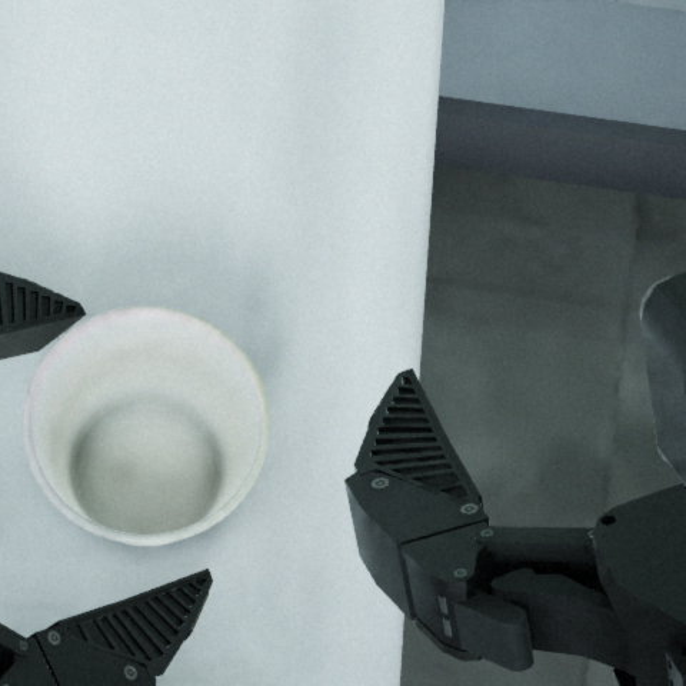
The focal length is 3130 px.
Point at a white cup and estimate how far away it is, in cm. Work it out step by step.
Location: (196, 419)
Opposite edges: (35, 369), (255, 479)
Apparent span = sqrt((255 - 35)^2 + (479 - 369)^2) = 246 px
Physical span ≈ 7.5 cm
Distance from the camera = focal length * physical span / apparent span = 3130 * 7.5 / 246 = 95.4 cm
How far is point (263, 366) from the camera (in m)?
1.04
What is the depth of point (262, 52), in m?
1.06
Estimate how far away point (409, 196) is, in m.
1.03
